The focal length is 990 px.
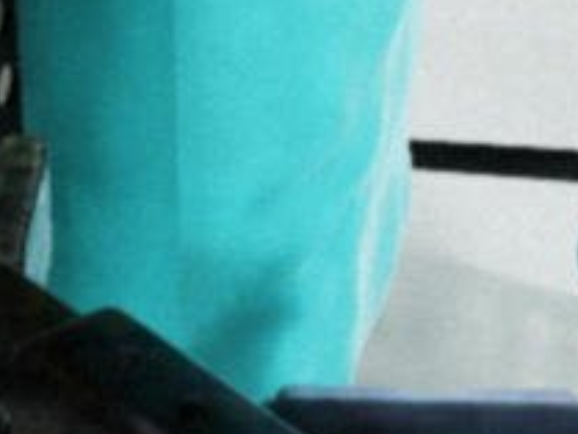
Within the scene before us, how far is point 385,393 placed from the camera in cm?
10.1

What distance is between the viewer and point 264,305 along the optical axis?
0.229 meters

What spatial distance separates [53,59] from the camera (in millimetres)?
216

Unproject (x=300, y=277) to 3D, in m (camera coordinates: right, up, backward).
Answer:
(0.002, -0.014, -0.237)

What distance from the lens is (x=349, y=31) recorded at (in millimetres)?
218

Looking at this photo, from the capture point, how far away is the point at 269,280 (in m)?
0.225

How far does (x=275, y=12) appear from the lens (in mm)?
196

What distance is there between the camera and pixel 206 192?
211mm

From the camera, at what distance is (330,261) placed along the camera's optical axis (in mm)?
249

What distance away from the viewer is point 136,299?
230 millimetres
